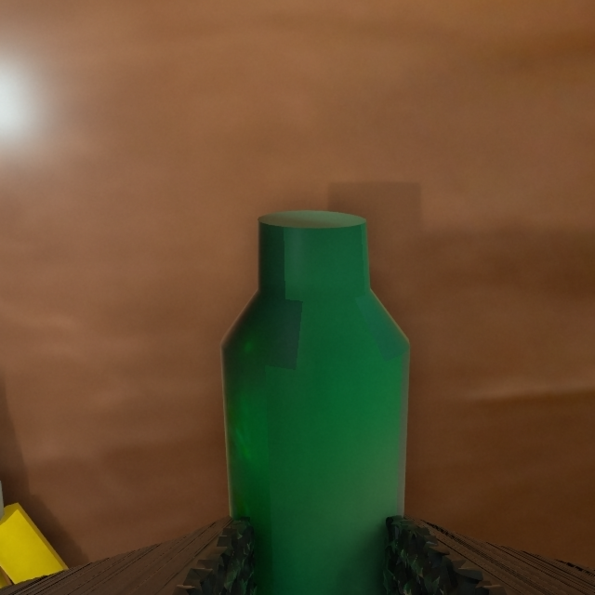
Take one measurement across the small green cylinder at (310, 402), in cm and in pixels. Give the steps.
Physical size ≈ 2.7 cm
Edges: (223, 402), (408, 402)
Size in pixels = 408 - 223 = 185 px
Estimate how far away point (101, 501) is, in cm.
13.8
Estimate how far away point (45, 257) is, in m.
0.122
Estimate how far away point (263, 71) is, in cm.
11.2
